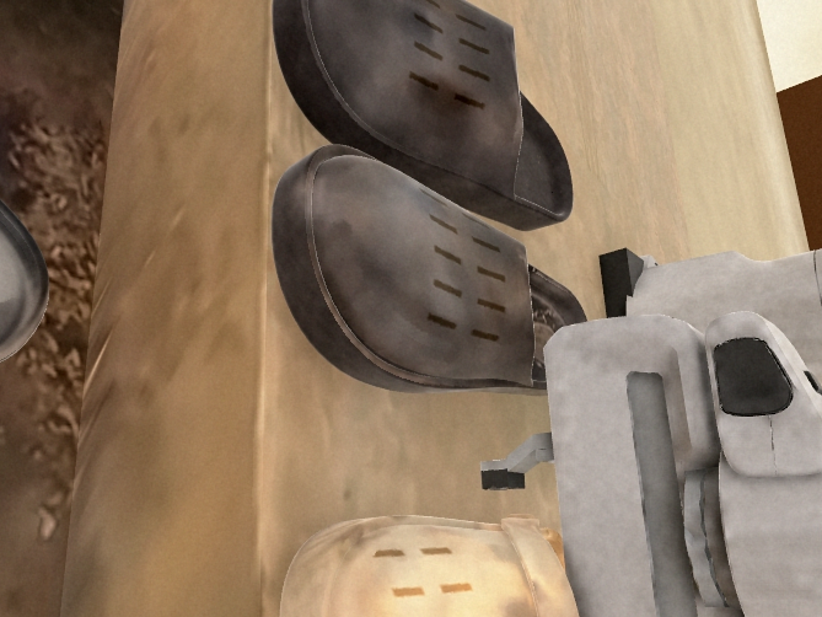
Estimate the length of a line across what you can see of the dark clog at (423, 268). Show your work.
Real size: about 10.7 cm
Opposite edges: (358, 380), (460, 207)
Size in the image = sqrt((460 - 358)^2 + (380 - 207)^2) = 201 px
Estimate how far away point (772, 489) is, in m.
0.23
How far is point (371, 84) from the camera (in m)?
0.33
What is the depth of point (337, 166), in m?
0.29
